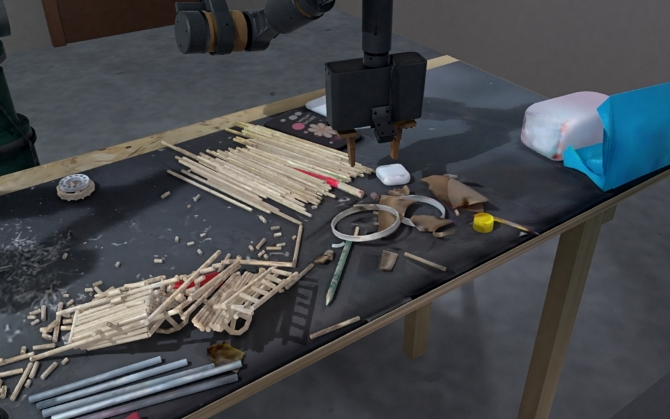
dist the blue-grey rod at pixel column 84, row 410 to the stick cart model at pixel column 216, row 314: 0.16 metres
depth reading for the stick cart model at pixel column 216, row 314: 0.68 metres
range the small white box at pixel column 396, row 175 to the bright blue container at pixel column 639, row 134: 0.38 metres
